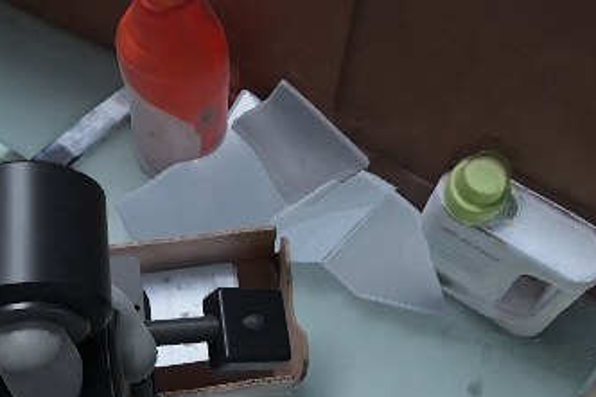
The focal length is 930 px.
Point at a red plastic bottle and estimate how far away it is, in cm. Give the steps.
Location: (173, 88)
Opposite edges: (124, 84), (227, 63)
Size in the image = √((227 - 124)² + (84 - 63)²) = 105 px
True size ≈ 8.7 cm
Depth = focal length × true size / size in the image = 930 × 8.7 / 105 = 77.1 cm
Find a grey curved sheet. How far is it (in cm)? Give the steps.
Location: (300, 149)
Opposite edges: (261, 102), (328, 182)
Size in the image = √((328 - 261)² + (182 - 102)²) = 104 px
True size ≈ 9.2 cm
Depth = focal length × true size / size in the image = 930 × 9.2 / 104 = 82.3 cm
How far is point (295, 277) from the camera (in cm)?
85.7
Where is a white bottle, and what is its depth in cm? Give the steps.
Location: (541, 236)
Opposite edges: (427, 203), (579, 294)
Size in the image = √((579 - 427)² + (294 - 203)²) = 177 px
True size ≈ 13.7 cm
Depth = focal length × true size / size in the image = 930 × 13.7 / 177 = 72.0 cm
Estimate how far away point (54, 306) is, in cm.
34.0
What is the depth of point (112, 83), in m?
0.930
